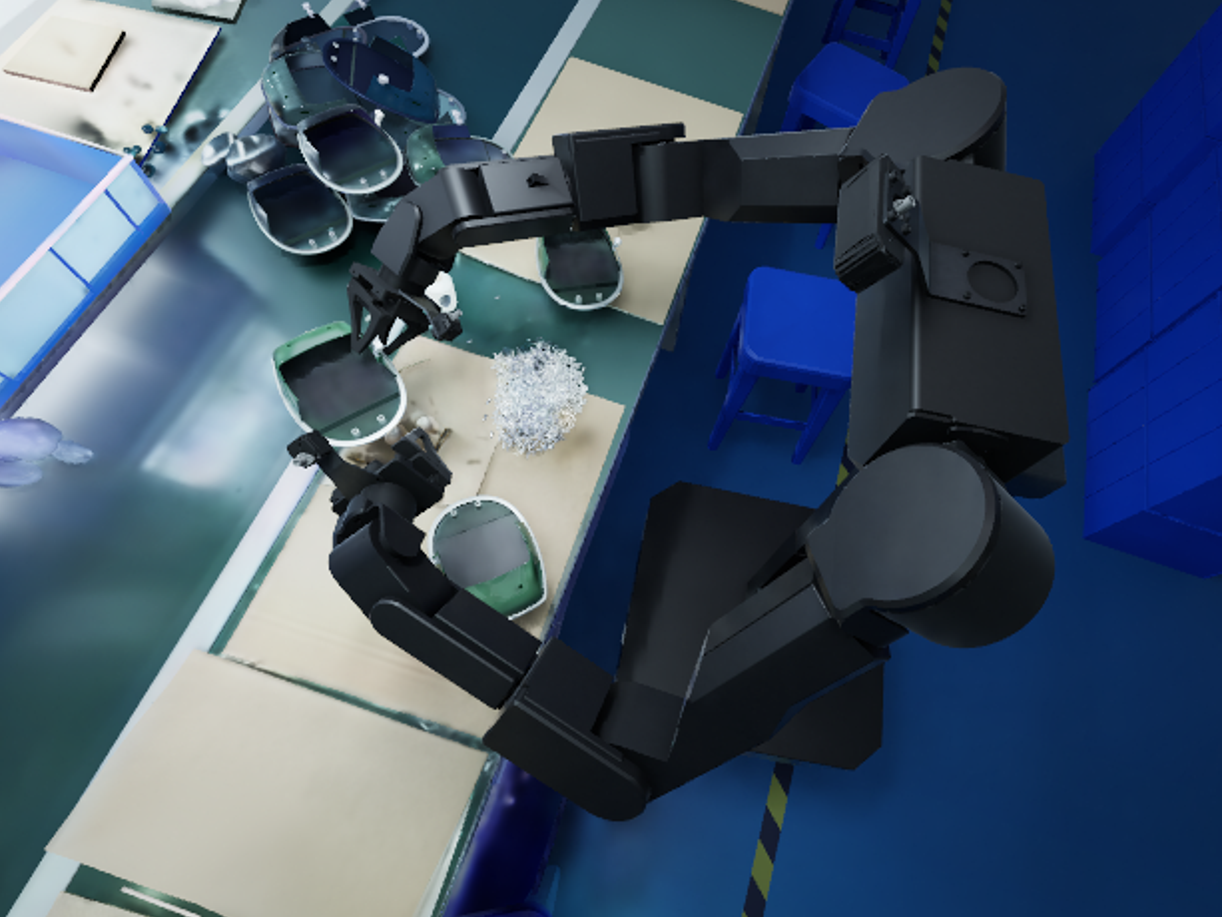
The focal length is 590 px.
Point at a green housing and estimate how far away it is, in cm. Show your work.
Pixel: (369, 409)
Endpoints: (289, 412), (390, 361)
Size in pixels = √((390 − 289)² + (412 − 361)²) = 113 px
Physical size ≈ 14.1 cm
Depth = focal length × physical size / size in pixels = 590 × 14.1 / 113 = 73.6 cm
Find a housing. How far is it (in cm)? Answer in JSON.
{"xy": [403, 82], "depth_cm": 106.8}
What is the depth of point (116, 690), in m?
0.755
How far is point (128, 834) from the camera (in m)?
0.682
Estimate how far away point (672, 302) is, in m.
1.048
